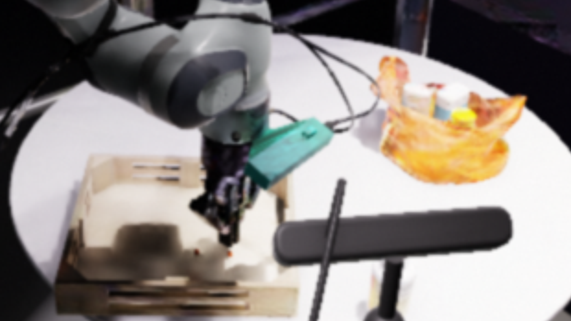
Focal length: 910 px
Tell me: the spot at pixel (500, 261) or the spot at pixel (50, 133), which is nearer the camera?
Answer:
The spot at pixel (500, 261).
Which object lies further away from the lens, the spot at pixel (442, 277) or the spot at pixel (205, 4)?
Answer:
The spot at pixel (442, 277).
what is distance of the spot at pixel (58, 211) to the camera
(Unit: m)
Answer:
1.32 metres.
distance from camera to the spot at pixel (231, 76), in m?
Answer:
0.97 metres.
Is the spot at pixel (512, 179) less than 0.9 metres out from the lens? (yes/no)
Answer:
No.
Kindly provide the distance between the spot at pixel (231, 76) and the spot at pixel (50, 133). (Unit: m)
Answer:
0.60 metres.
